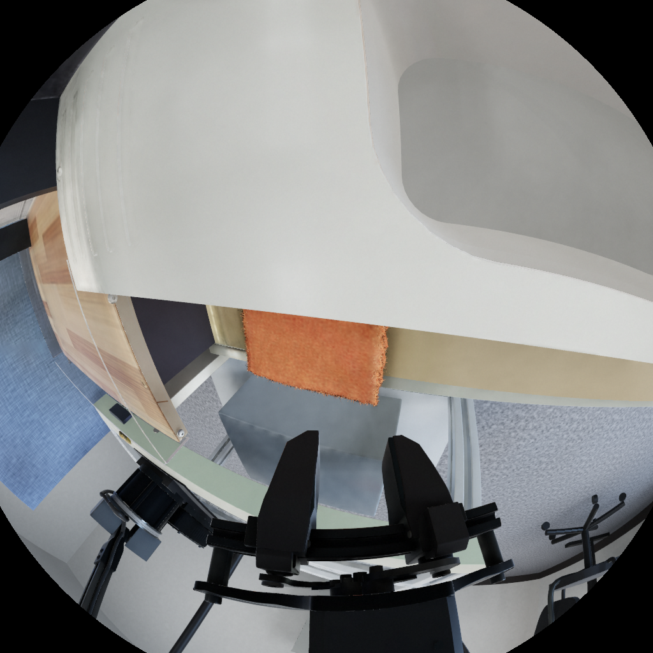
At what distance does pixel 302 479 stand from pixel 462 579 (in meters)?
0.059

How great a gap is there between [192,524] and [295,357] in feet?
1.270

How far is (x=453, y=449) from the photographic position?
316 millimetres

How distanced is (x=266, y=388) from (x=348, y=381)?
0.420m

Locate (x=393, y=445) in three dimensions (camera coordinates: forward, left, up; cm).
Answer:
(9.0, -2.6, -4.6)

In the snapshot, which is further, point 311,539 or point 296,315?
point 296,315

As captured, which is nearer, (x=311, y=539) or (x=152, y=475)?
(x=311, y=539)

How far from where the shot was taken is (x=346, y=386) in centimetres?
16.8

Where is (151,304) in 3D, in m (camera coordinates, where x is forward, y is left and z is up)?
(0.145, 0.118, 0.015)

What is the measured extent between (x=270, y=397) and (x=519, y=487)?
3.816 ft

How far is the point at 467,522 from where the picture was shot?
0.061 m

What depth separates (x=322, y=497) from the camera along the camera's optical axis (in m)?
0.511

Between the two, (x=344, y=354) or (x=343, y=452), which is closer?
(x=344, y=354)

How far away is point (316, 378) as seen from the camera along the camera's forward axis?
175mm

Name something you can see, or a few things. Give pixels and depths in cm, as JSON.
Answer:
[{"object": "orange cloth", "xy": [345, 354], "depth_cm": 15.5}]

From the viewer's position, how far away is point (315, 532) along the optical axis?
0.062 metres

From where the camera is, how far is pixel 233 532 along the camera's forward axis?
6.0cm

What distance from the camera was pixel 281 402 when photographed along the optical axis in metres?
0.504
